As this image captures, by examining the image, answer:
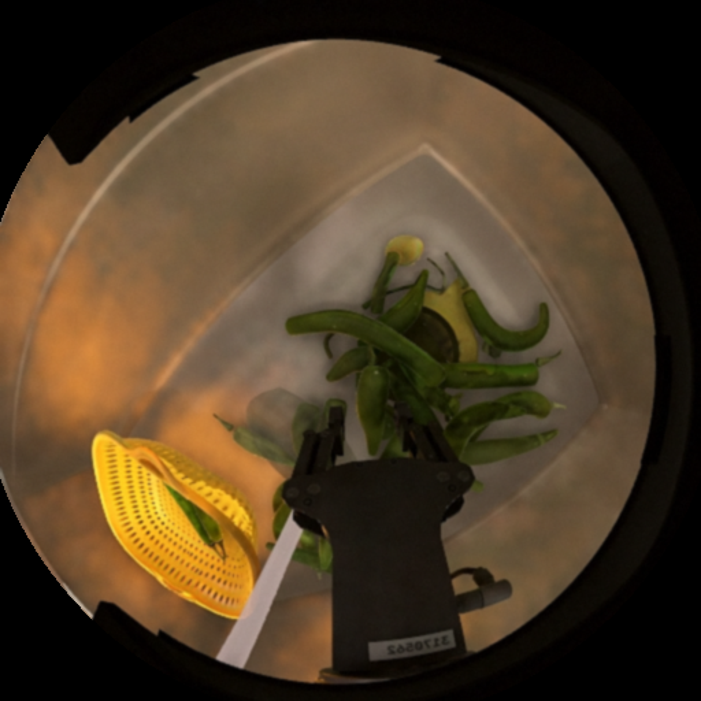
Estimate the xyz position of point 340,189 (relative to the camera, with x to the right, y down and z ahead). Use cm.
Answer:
(-0.9, -13.7, 19.0)

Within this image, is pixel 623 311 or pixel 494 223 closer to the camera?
pixel 623 311

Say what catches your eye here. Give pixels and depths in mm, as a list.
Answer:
- yellow plastic basket (154,457): 150 mm
- hooked green pepper (482,316): 187 mm
- long green pepper (329,316): 188 mm
- straight green pepper (475,371): 189 mm

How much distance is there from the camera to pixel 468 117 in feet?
0.405

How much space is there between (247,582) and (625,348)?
465 mm

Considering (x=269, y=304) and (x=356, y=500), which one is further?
(x=269, y=304)

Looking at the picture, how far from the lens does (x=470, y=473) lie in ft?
0.338

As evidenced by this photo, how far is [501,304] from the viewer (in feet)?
0.633

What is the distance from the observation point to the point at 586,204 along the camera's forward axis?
0.323ft

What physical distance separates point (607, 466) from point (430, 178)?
12.32 inches

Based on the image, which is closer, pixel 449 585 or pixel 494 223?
pixel 449 585

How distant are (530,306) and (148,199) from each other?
0.924 ft

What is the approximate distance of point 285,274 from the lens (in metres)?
0.209

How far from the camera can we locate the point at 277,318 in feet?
0.695

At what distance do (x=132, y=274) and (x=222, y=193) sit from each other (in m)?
0.072

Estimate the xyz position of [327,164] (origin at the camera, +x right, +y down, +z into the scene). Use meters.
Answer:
(-0.016, -0.134, 0.152)

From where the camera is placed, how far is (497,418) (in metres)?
0.175

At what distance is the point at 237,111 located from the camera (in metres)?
0.074
